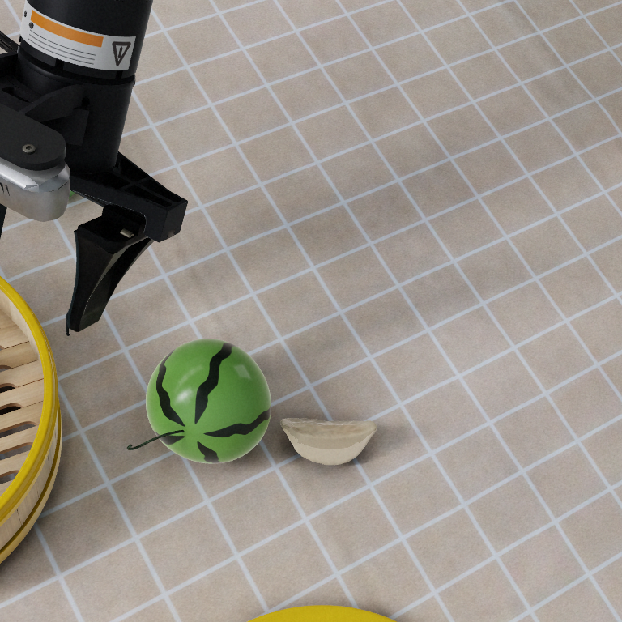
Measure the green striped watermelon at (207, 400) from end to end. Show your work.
True span ≈ 7.4 cm
Edge pixels: (146, 390), (271, 411)
Span in pixels = √((271 − 146)² + (411 − 390)²) = 127 px
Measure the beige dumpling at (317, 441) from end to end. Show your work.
True span ≈ 4.8 cm
Edge pixels: (290, 440), (366, 443)
Span in pixels = √((366 − 290)² + (443 − 440)²) = 76 px
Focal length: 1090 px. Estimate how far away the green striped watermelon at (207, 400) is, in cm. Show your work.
Depth = focal length × true span ÷ span in pixels = 1090 × 7.4 ÷ 127 = 63.5 cm
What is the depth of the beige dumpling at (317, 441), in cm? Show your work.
Depth = focal length × true span ÷ span in pixels = 1090 × 4.8 ÷ 76 = 68.8 cm
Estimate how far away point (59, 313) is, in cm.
71.4
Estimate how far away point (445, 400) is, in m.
0.734
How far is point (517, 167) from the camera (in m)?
0.840
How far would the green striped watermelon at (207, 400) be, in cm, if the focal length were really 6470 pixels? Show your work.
Depth = focal length × true span ÷ span in pixels = 6470 × 7.4 ÷ 127 = 377.0 cm
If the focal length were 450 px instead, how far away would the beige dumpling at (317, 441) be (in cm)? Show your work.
Depth = focal length × true span ÷ span in pixels = 450 × 4.8 ÷ 76 = 28.4 cm
